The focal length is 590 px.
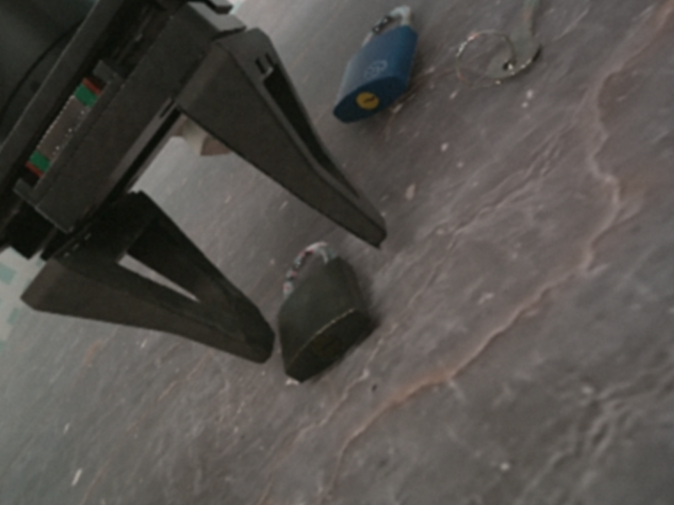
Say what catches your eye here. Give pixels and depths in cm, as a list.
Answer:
- black padlock (327,305): 18.5 cm
- key (522,32): 20.2 cm
- blue padlock (368,69): 24.8 cm

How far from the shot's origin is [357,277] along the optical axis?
0.672 ft

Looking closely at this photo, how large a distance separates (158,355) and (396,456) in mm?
180

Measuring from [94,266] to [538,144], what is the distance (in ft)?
0.430

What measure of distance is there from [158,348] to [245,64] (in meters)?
0.199

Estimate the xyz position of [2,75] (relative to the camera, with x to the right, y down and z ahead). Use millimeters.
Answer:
(-88, -47, 143)

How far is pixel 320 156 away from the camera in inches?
7.42

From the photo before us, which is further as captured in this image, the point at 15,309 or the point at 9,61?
the point at 15,309

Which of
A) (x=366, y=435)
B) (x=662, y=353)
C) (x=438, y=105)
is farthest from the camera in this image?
(x=438, y=105)

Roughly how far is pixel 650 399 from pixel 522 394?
26 mm

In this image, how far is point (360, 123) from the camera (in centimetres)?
26.4

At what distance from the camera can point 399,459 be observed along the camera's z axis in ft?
0.499

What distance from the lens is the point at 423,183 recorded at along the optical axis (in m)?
0.205

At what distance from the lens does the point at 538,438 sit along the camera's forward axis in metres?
0.129

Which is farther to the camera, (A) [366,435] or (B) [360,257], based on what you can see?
(B) [360,257]

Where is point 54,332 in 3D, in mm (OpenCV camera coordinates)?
(-249, 70, 504)

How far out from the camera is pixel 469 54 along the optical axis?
0.741 feet

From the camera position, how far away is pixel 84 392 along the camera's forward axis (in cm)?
35.7
